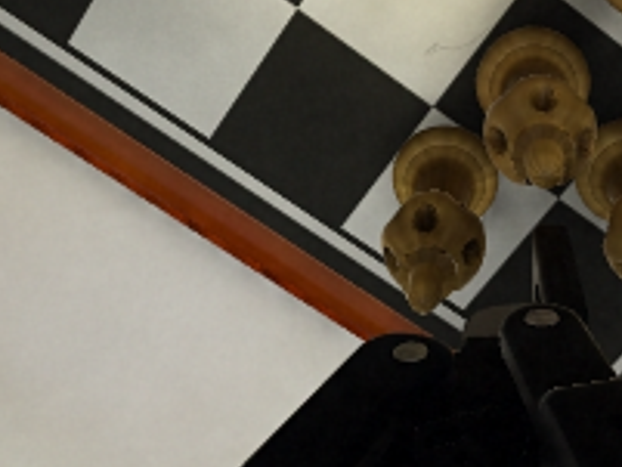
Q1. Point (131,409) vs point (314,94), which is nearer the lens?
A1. Point (314,94)

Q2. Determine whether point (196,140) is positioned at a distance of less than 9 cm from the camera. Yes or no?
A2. No

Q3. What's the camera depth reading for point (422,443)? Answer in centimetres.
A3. 11.1 cm

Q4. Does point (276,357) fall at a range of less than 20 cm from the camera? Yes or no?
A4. No

